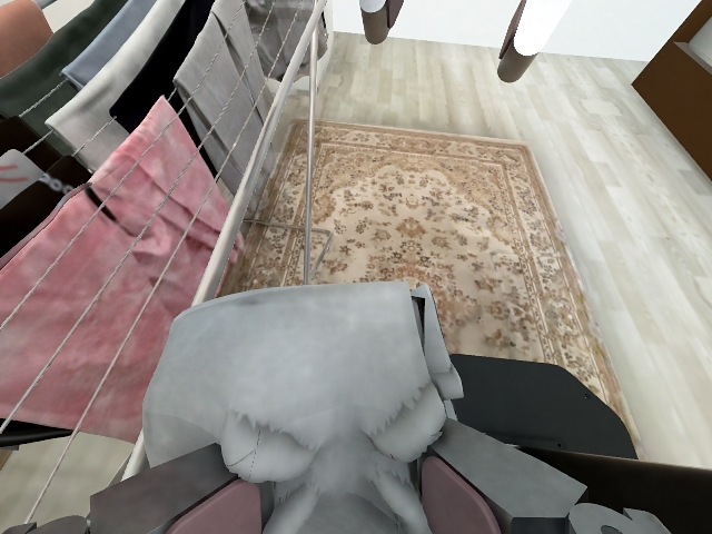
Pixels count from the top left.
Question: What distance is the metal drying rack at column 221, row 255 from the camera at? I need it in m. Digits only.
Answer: 0.242

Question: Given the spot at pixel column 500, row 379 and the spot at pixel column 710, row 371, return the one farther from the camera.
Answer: spot at pixel column 710, row 371

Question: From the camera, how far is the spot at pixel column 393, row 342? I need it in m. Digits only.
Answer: 0.132

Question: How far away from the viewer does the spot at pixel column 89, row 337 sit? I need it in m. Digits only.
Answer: 0.361

